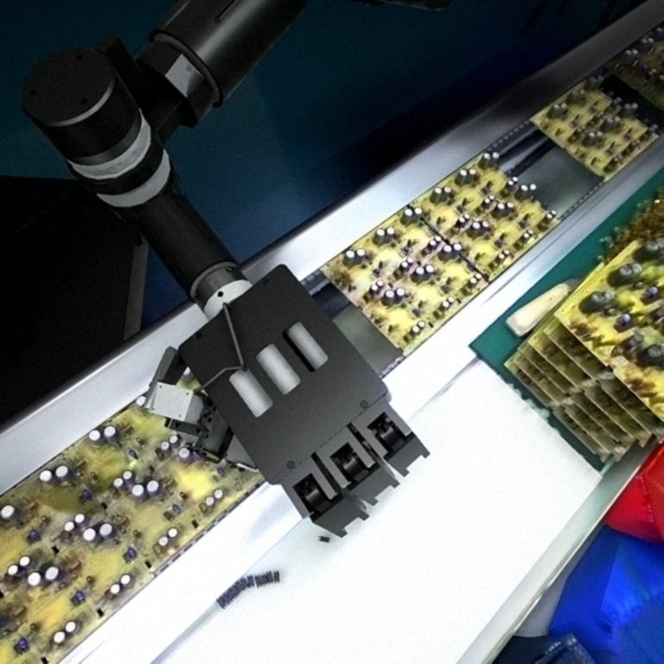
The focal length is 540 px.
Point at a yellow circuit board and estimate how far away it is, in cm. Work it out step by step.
Position in the image: (437, 284)
Edge pixels: (368, 233), (446, 322)
Apparent size = √((446 - 368)² + (322 - 233)²) = 118 px
Real size ≈ 14.6 cm
Distance from the camera = focal length × real size / apparent size = 540 × 14.6 / 118 = 66.8 cm
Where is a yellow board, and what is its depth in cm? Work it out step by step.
Position in the image: (602, 139)
Edge pixels: (562, 95), (636, 156)
Apparent size = √((636 - 562)² + (156 - 95)²) = 96 px
Real size ≈ 14.6 cm
Distance from the camera = focal length × real size / apparent size = 540 × 14.6 / 96 = 82.1 cm
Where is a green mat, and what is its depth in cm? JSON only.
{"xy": [488, 350], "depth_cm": 62.4}
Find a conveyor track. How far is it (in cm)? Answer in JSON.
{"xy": [458, 150], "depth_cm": 75.1}
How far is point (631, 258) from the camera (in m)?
0.56
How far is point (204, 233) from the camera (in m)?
0.44
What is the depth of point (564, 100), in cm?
83.1
